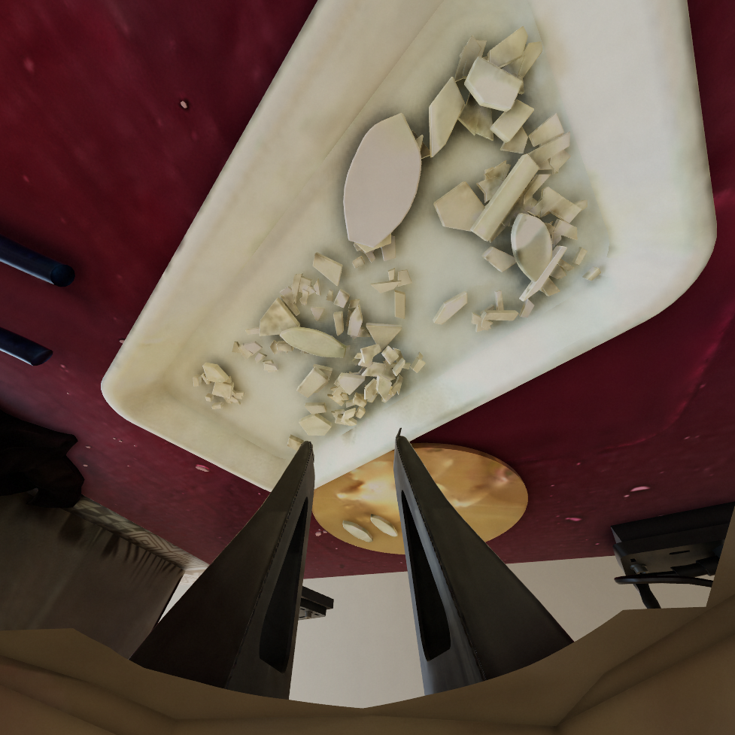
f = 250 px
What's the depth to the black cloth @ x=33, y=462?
19.9 cm
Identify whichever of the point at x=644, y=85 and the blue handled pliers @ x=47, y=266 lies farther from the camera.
the blue handled pliers @ x=47, y=266
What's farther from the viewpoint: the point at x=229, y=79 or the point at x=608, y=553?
the point at x=608, y=553
